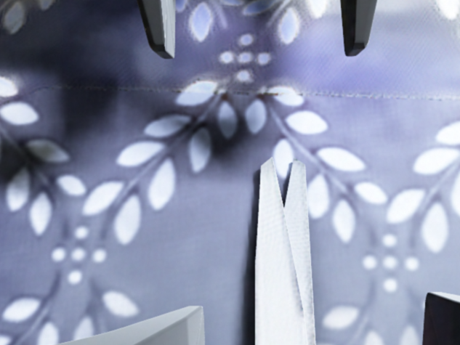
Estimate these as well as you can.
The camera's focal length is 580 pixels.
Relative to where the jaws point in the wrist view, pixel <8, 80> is 0.038 metres up.
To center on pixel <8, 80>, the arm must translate left.
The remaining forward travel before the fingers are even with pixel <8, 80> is 0.078 metres.
